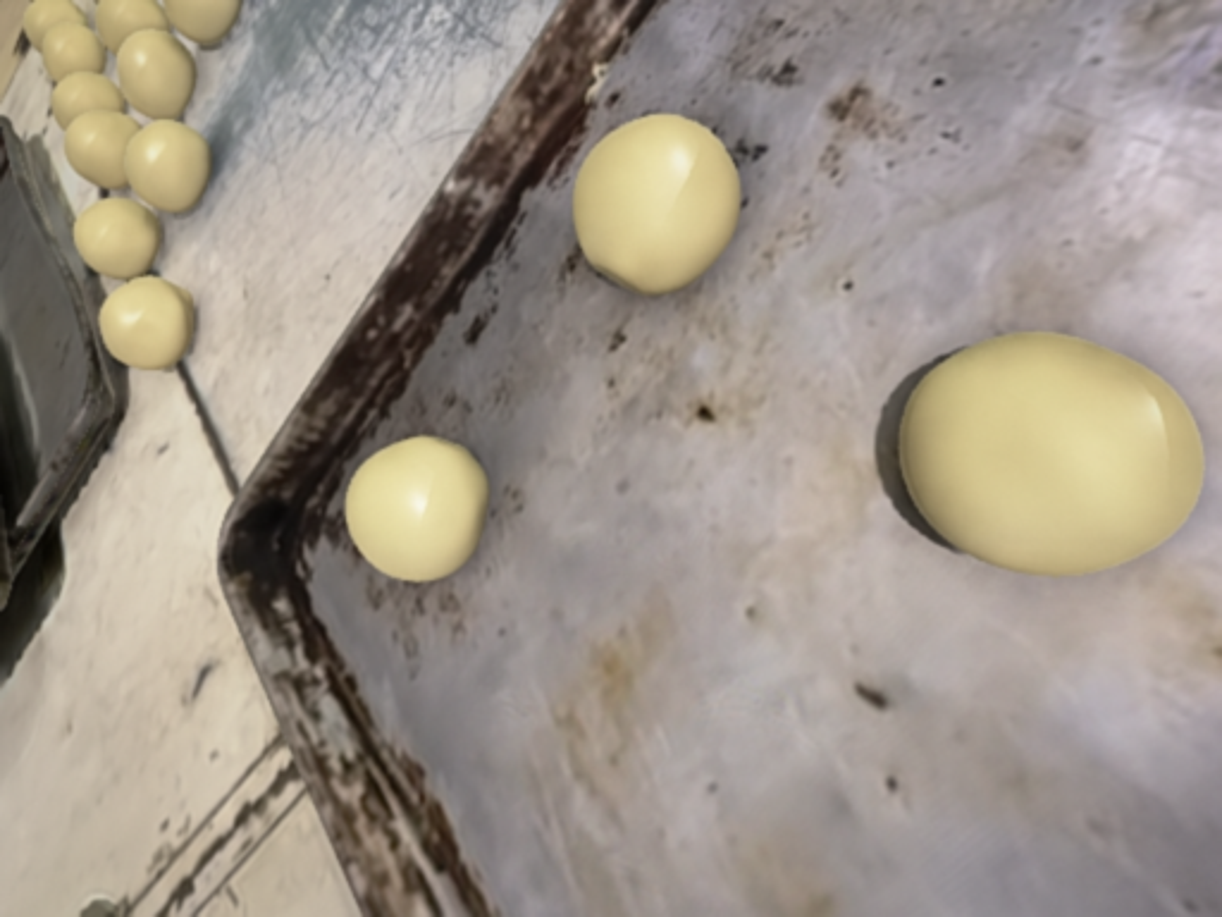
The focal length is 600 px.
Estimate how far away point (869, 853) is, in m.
0.161
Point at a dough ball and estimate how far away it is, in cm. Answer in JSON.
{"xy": [1051, 454], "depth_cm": 12.5}
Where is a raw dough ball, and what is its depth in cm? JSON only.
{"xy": [650, 216], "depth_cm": 19.1}
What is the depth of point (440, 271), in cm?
26.6
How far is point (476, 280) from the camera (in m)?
0.263
